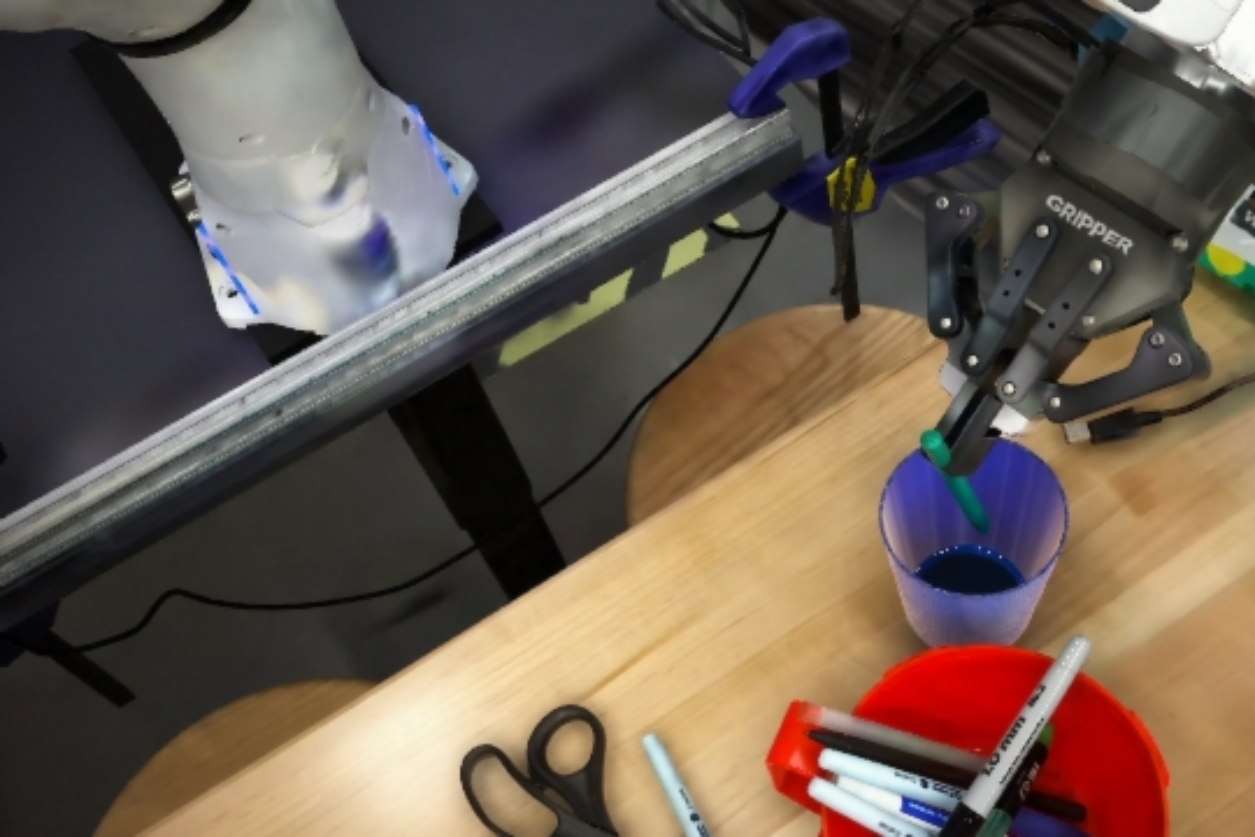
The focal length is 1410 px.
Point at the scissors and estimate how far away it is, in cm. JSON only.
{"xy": [572, 789], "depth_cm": 66.1}
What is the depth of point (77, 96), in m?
1.03
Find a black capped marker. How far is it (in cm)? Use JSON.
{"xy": [1040, 714], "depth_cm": 57.7}
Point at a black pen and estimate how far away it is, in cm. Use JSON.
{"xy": [933, 768], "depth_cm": 59.4}
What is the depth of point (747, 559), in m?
0.72
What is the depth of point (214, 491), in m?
0.86
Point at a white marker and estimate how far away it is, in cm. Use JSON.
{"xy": [916, 787], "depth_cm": 58.5}
